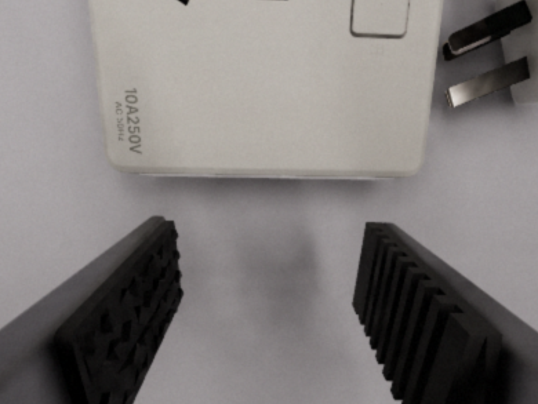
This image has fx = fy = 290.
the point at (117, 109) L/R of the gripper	left
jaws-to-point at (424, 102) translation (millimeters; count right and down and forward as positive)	40, -38, 18
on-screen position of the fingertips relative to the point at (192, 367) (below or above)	above
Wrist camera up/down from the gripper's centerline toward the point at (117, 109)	up
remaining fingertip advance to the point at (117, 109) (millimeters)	16
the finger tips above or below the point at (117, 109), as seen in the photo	below
